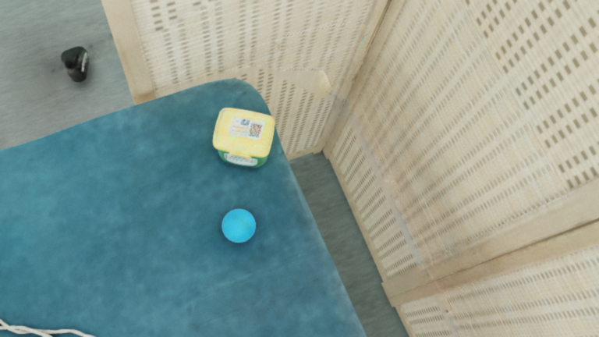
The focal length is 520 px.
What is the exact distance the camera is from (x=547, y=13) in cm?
63.7

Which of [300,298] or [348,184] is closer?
[300,298]

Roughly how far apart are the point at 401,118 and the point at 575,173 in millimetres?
458

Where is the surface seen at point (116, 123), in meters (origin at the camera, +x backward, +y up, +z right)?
(-0.855, 0.073, -0.299)

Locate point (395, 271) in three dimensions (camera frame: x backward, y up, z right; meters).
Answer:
(-1.418, -0.280, 0.261)

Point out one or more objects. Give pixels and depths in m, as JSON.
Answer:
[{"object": "blue ball", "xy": [236, 229], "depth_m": 0.772}]

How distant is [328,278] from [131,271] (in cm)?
29.8

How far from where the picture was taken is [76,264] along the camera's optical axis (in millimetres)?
775

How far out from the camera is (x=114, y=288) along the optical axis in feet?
2.526

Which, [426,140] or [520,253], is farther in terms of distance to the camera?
[426,140]

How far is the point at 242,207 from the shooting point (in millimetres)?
832

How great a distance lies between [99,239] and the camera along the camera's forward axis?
791 millimetres

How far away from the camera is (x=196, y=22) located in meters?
0.798

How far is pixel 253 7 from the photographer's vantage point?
824 mm

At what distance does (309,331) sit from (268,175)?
0.253 m

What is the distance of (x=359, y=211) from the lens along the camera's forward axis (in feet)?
5.063

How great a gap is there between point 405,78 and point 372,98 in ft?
0.600

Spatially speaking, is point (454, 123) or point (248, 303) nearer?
point (248, 303)
